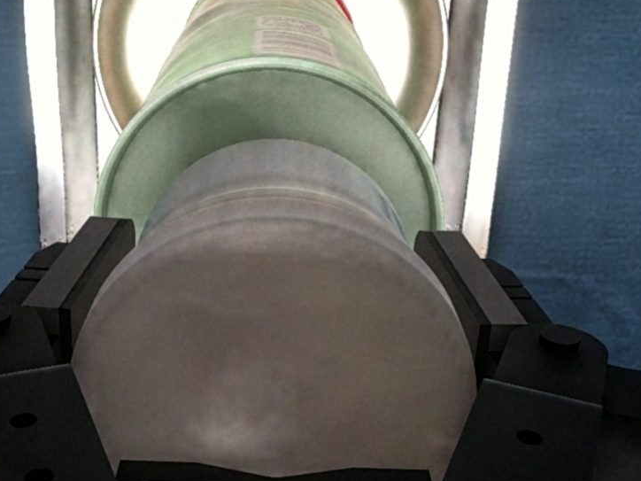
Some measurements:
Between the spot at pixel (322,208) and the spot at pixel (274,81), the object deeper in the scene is the spot at pixel (274,81).
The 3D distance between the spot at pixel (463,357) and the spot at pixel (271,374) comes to 0.024 metres.
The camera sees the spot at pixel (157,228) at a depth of 0.123 metres.
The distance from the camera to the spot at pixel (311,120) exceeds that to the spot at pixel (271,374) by 0.058 metres.
